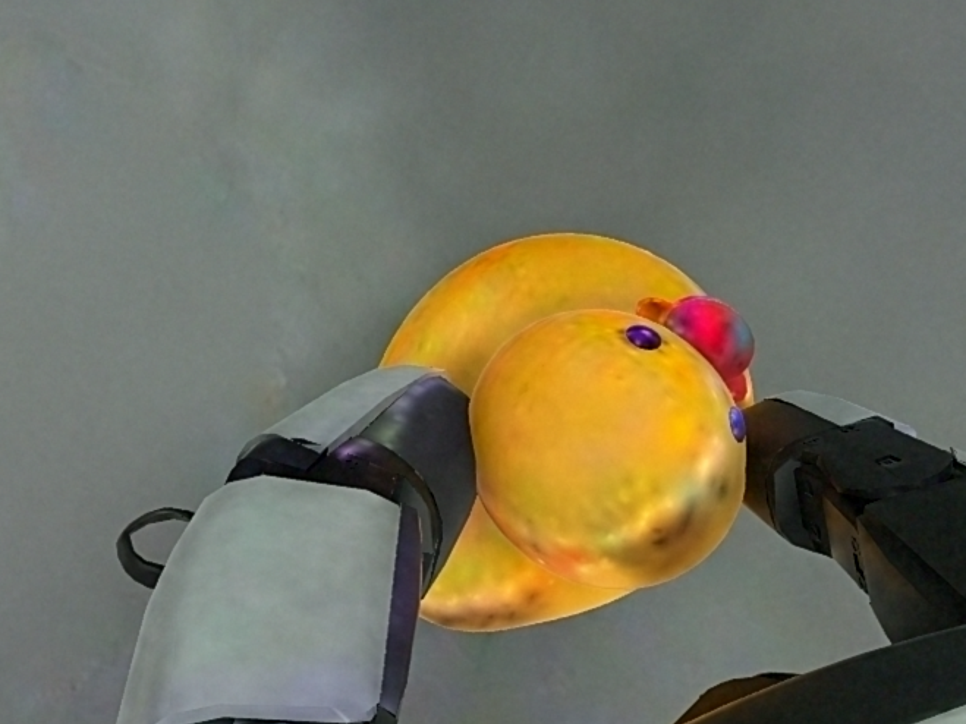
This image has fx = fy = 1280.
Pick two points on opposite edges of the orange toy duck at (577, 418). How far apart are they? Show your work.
Physical size ~ 6.5 cm
Edge pixels: (547, 234), (607, 602)
Apparent size = sqrt((607 - 547)**2 + (602 - 234)**2) = 373 px
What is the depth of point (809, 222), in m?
0.276
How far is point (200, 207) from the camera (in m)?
0.279
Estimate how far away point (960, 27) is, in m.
0.266
